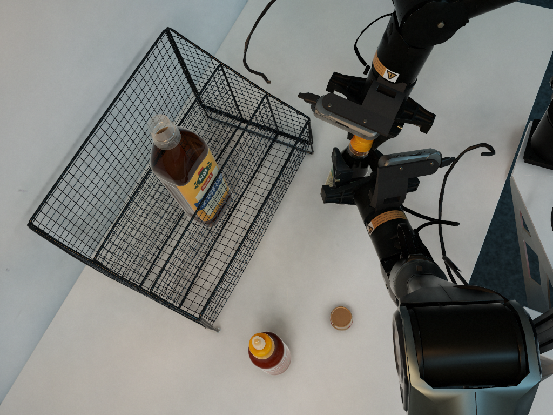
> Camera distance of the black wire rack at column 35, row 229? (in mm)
About 657 millimeters
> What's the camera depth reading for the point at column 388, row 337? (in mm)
About 770 millimeters
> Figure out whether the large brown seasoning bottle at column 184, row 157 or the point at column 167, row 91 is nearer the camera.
The large brown seasoning bottle at column 184, row 157
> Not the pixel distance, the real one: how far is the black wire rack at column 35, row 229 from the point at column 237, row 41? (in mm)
About 584 millimeters
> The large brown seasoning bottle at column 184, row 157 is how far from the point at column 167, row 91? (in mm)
About 318 millimeters
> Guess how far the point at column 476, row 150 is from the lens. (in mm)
About 873 millimeters
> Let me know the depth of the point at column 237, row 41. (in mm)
About 1046 millimeters
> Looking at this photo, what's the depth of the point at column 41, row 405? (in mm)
About 802 millimeters
